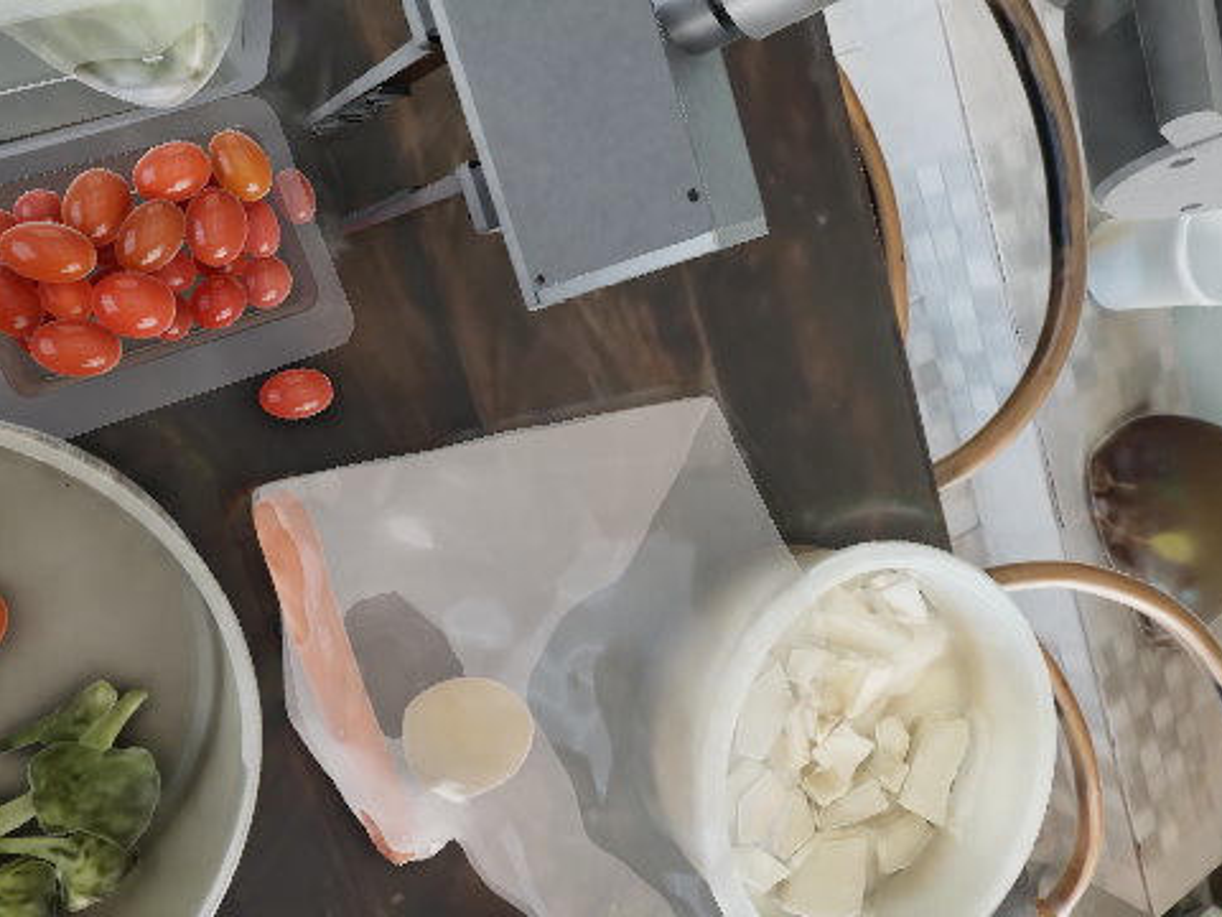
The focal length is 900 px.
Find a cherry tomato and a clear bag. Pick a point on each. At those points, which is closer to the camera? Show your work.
Cherry tomato: at (156, 312), depth ≈ 36.8 cm
Clear bag: at (571, 676), depth ≈ 45.8 cm
Compare the depths: 36.8 < 45.8
Closer to the camera: cherry tomato
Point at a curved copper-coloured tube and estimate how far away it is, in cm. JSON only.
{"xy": [1106, 579], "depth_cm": 74.8}
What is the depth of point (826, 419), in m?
0.558
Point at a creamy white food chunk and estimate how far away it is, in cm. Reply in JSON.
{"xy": [831, 872], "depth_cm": 49.4}
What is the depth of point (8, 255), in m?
0.348
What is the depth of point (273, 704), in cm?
43.4
